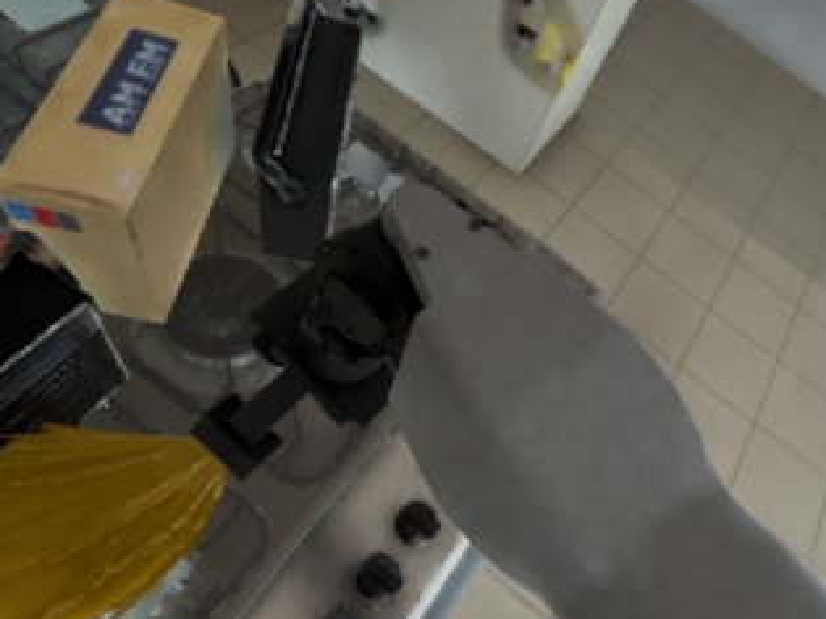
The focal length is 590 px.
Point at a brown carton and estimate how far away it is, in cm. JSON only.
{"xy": [93, 137], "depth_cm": 44.5}
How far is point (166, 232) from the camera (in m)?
0.509
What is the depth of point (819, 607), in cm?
21.3
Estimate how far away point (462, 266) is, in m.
0.247
